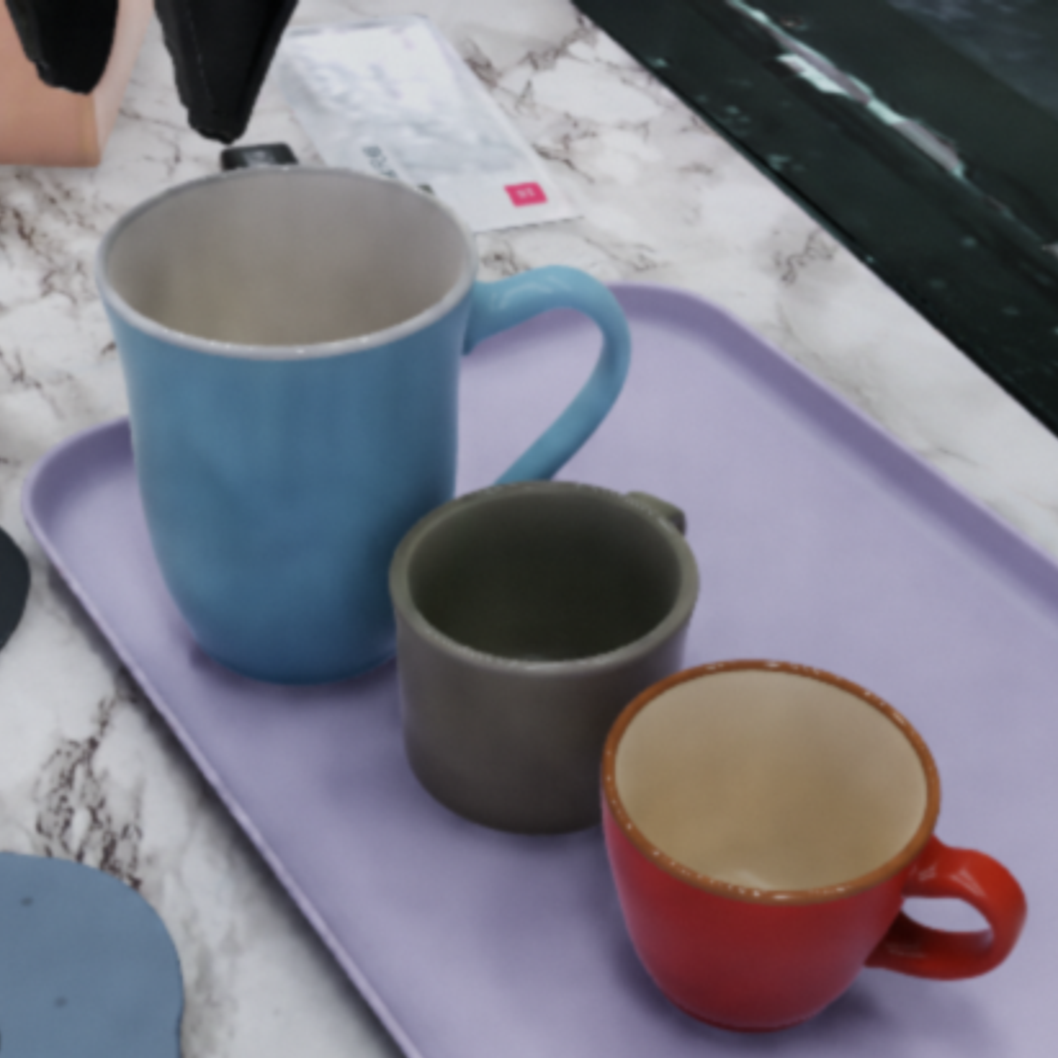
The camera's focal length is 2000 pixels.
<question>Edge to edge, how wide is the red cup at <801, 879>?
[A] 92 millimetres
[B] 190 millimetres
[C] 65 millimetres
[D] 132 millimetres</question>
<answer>[C]</answer>
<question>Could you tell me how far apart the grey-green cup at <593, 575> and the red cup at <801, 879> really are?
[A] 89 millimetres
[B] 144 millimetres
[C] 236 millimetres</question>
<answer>[A]</answer>
